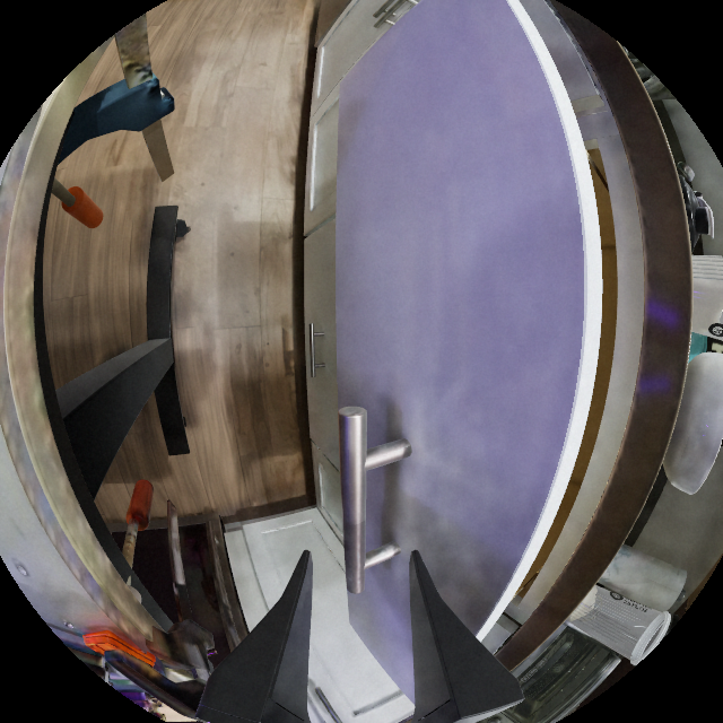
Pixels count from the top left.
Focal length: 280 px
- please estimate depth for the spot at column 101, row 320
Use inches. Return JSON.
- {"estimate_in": 23.1}
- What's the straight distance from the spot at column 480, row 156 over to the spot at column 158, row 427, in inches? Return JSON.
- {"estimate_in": 39.1}
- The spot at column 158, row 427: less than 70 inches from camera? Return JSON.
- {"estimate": true}
